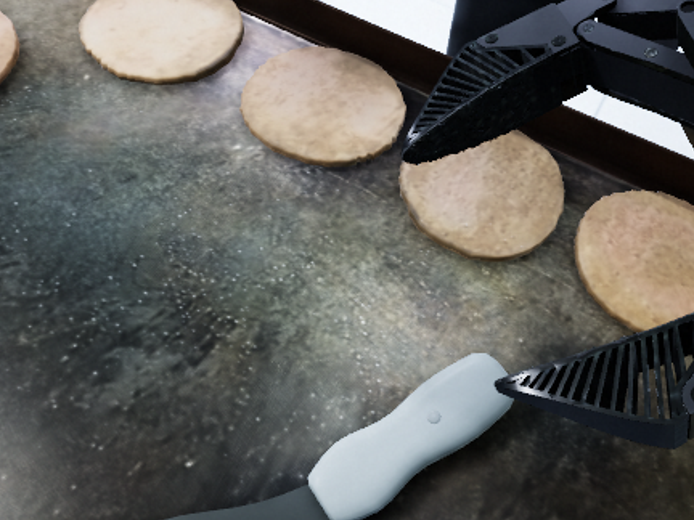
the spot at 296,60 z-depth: 52.7 cm
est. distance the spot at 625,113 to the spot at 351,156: 172.7 cm
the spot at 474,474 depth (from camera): 38.2 cm
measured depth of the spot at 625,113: 196.1 cm
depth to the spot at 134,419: 39.6 cm
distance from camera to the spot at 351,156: 48.2 cm
